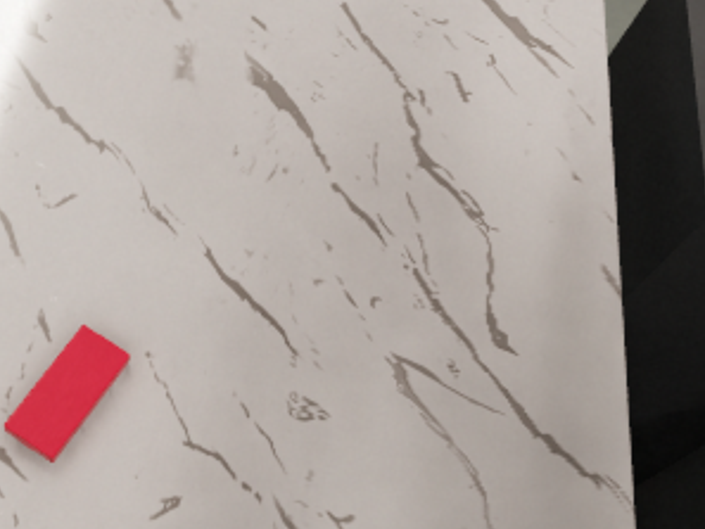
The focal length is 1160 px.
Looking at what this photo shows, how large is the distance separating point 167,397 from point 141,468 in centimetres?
2.6

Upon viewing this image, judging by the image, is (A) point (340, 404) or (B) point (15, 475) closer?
(B) point (15, 475)

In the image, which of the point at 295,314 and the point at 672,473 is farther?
the point at 672,473

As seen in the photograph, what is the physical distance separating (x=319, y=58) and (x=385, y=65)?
27mm

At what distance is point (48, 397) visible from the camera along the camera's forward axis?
376 mm

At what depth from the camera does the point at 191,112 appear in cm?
44.1

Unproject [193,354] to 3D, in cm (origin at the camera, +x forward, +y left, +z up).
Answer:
(39.9, 5.5, -3.1)

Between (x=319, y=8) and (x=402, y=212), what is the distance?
98mm

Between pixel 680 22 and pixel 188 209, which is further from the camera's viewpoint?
pixel 680 22

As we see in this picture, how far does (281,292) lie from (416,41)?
5.14 inches

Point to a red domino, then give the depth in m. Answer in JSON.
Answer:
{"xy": [81, 392], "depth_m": 0.379}

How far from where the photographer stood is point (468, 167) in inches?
17.99

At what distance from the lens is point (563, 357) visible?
16.91 inches

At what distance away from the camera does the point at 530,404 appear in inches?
16.47

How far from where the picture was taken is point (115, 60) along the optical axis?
1.457ft

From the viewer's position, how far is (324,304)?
0.418 metres

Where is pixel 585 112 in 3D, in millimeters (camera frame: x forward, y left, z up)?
(481, -95, 62)

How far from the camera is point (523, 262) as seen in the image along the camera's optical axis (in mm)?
443
